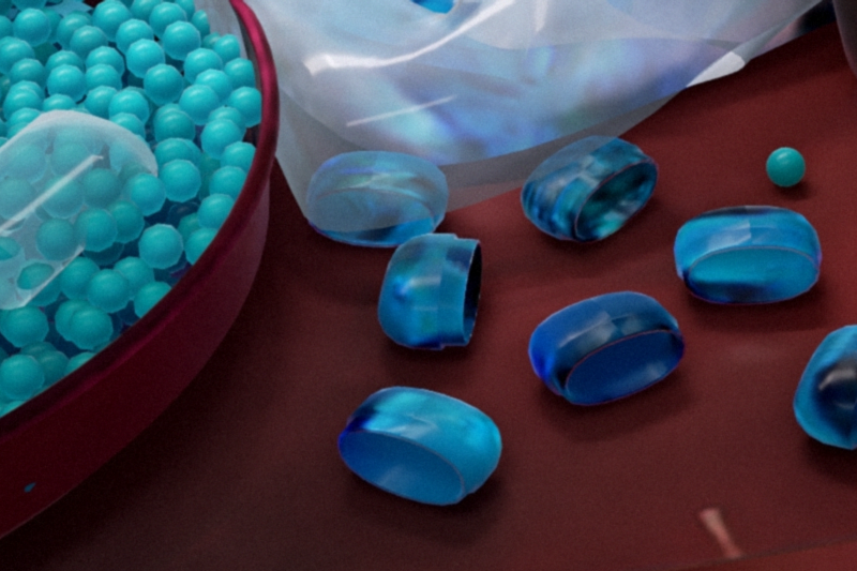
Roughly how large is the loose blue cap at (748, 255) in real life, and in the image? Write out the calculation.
True size ≈ 3.6 cm
Edge pixels: (675, 255), (821, 255)
Apparent size = 821 - 675 = 146 px
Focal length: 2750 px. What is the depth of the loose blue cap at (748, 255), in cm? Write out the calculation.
Depth = focal length * true size / apparent size = 2750 * 3.6 / 146 = 67.8 cm
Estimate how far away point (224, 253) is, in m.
0.633
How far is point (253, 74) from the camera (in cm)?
71.0
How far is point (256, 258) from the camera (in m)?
0.674
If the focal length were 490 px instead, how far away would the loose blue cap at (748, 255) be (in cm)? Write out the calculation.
Depth = focal length * true size / apparent size = 490 * 3.6 / 146 = 12.1 cm
